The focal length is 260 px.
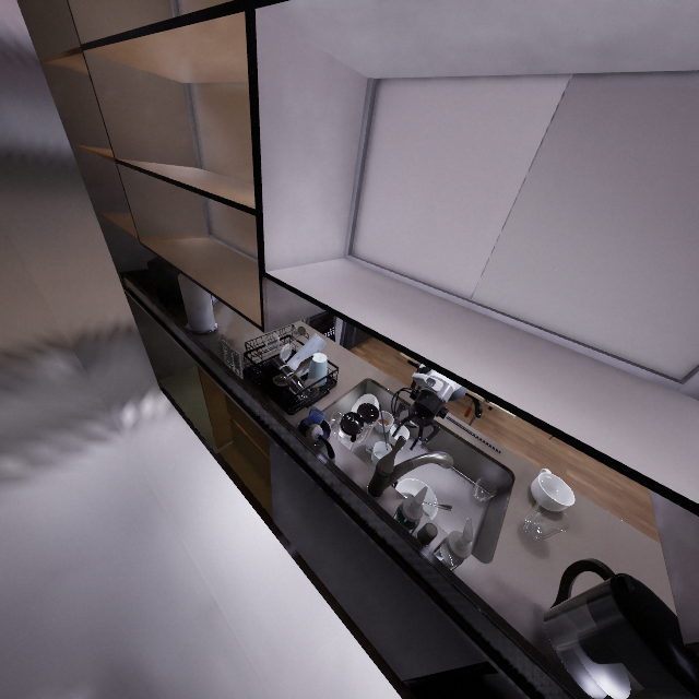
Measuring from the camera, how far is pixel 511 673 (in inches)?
22.37

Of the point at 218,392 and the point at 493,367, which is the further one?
the point at 218,392

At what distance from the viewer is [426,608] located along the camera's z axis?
702 mm

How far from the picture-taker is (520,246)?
53.7 centimetres

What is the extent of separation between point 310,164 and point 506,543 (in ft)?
3.845

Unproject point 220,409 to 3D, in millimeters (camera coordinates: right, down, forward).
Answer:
(-781, 359, 1548)

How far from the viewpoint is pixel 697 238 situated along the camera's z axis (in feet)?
1.300

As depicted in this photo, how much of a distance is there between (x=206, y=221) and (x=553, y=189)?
1.406 meters

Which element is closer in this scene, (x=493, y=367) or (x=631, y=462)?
(x=631, y=462)

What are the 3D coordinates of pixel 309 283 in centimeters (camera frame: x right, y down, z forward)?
(-9.4, -15.6, 60.5)

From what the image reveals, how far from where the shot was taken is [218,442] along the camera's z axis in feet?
5.516

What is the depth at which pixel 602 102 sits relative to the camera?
40.6 cm

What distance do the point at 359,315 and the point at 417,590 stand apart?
2.500 ft

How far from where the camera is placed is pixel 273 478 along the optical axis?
114.7cm

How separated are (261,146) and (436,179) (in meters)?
0.381

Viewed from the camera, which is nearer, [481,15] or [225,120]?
[481,15]

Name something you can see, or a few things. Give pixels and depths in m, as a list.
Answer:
- faucet spout (398, 473): 0.774 m
- pale rectangular panel (428, 181): 0.602 m
- clear glass (546, 528): 0.745 m
- black container (569, 627): 0.578 m

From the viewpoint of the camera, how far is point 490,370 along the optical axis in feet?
1.380
